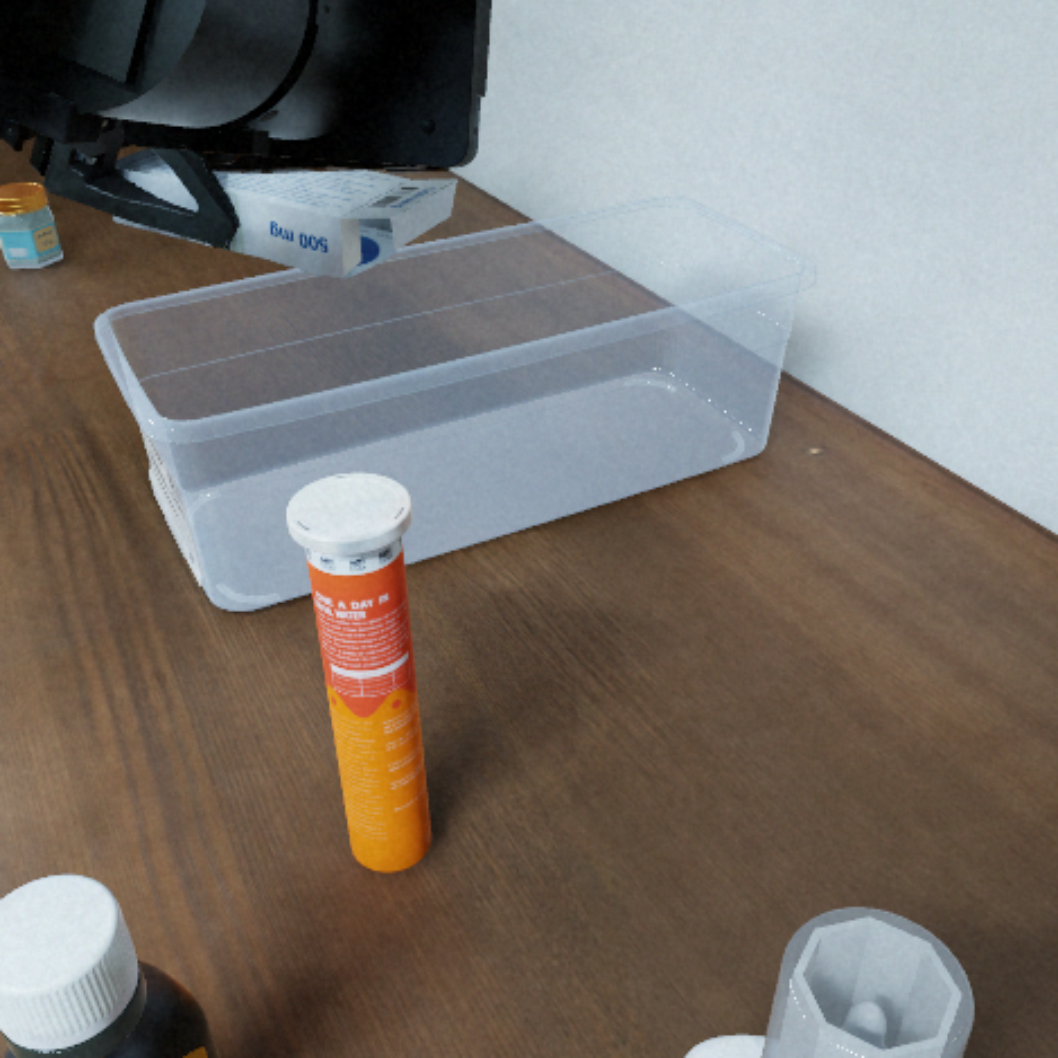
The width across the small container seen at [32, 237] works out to 4.0cm.
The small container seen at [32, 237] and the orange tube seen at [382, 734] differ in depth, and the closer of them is the orange tube.
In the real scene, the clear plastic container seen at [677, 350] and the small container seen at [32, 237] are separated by 52.9cm, point to point.
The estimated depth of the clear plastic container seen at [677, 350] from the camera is 52.6cm.
